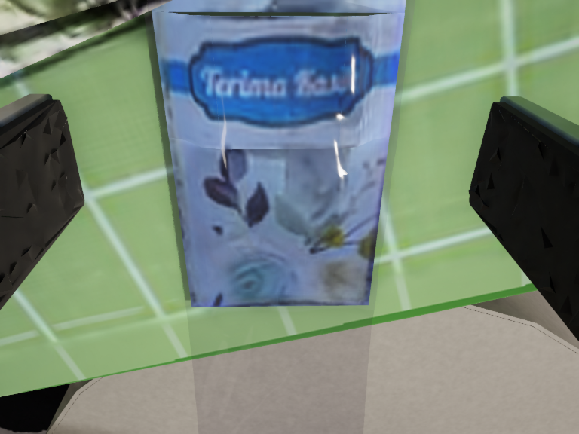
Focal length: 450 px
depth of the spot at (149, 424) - 0.325 metres.
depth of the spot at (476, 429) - 0.336 metres.
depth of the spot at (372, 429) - 0.333 metres.
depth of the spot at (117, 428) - 0.326 metres.
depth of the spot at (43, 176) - 0.077 metres.
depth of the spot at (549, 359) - 0.300 metres.
